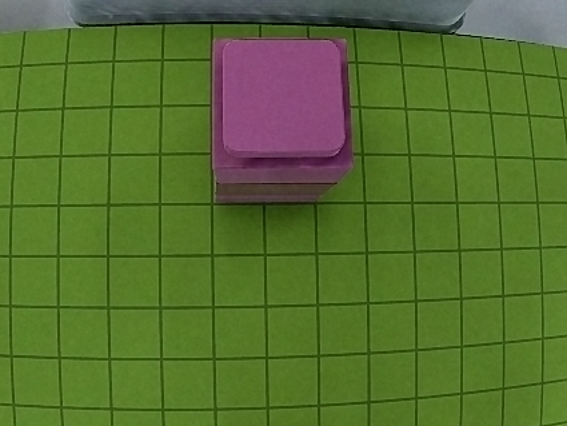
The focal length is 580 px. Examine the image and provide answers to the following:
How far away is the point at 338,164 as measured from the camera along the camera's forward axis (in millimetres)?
129

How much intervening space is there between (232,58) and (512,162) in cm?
11.6

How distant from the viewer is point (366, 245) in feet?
0.60

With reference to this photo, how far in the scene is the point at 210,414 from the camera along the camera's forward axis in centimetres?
17.0

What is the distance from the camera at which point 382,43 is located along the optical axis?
0.19 m

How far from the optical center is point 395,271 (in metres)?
0.18

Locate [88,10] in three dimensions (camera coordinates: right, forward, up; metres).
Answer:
(-0.066, 0.180, 0.069)

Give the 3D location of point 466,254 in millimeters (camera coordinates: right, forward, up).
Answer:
(61, 187, -14)

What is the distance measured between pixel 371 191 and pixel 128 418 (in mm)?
106

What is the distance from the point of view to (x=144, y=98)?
0.18m

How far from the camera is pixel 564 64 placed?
0.661 ft

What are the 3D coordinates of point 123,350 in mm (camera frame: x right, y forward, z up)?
(-49, 169, -42)

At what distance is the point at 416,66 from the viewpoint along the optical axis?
0.632 ft

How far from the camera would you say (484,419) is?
7.11 inches

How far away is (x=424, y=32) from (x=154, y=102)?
3.86 inches
